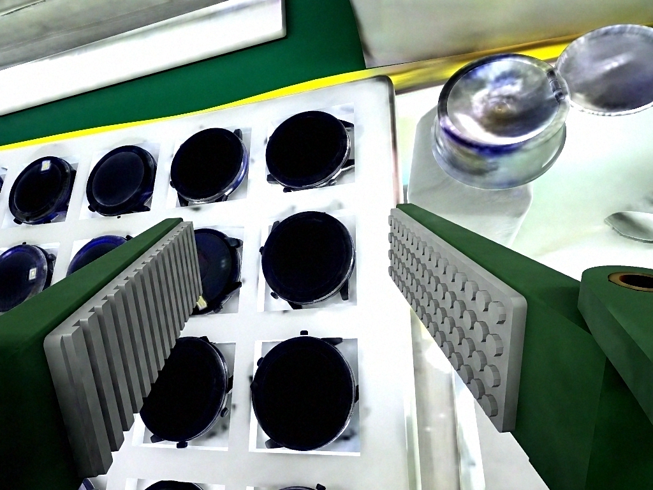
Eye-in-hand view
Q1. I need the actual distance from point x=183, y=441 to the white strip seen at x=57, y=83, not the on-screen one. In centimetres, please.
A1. 37 centimetres.

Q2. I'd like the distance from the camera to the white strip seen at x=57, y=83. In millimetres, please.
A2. 385 millimetres.

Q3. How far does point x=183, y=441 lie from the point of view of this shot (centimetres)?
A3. 20 centimetres.

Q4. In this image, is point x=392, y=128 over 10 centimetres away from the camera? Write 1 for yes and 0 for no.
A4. 1

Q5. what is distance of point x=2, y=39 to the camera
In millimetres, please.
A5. 389 millimetres.

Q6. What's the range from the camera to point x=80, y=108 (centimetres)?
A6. 38 centimetres.

